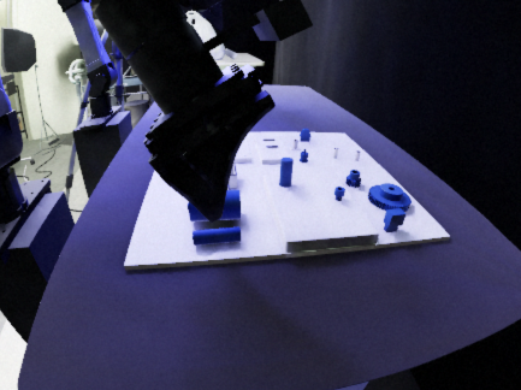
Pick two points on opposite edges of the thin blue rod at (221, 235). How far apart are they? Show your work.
Physical span ≈ 4.9 cm
Opposite edges: (192, 238), (240, 234)
Span in pixels = √((240 − 192)² + (238 − 234)²) = 48 px
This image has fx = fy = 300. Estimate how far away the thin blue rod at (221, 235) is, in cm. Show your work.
Distance from the camera = focal length × physical span / span in pixels = 300 × 4.9 / 48 = 30.6 cm
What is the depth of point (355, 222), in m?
0.336
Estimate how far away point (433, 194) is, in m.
0.464
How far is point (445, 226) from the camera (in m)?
0.386
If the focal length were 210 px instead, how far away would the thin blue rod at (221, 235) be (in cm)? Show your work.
Distance from the camera = focal length × physical span / span in pixels = 210 × 4.9 / 48 = 21.4 cm
